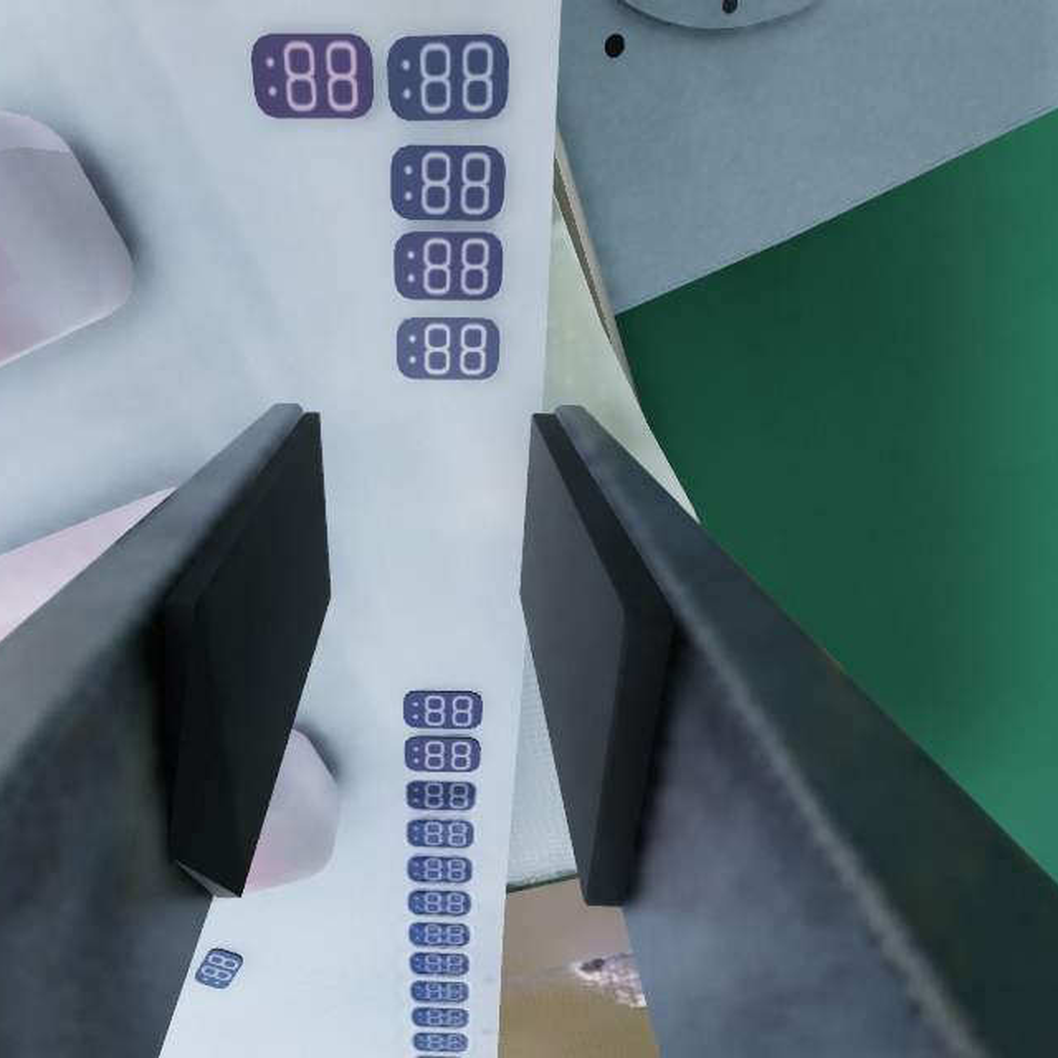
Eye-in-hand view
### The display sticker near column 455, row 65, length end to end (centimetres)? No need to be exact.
about 2 cm

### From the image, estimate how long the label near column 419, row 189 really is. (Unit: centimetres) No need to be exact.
about 2 cm

